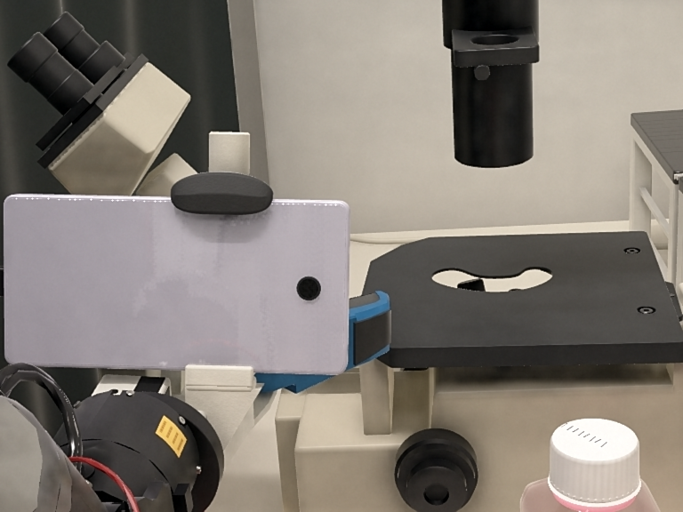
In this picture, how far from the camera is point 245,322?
~529 millimeters

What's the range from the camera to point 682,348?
~695 millimeters

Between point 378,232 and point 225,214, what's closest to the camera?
point 225,214

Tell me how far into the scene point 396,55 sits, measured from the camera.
~1299 millimeters

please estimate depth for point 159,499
~451 millimeters

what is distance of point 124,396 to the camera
~500 millimeters

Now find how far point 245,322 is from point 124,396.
~60 millimeters

